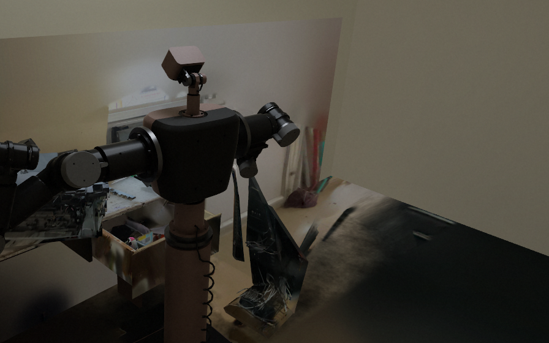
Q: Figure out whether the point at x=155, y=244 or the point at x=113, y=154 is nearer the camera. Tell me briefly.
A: Should be the point at x=113, y=154.
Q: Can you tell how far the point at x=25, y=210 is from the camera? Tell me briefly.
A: 4.0 ft, roughly.
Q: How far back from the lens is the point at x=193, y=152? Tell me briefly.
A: Around 4.8 ft.
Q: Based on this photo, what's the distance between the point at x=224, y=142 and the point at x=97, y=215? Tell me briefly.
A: About 1.8 ft apart.
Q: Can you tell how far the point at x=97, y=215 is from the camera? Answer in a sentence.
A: That's 5.5 ft.
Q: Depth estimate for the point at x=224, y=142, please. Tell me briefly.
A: Roughly 5.0 ft.
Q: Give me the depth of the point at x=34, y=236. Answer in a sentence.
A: It's 5.4 ft away.
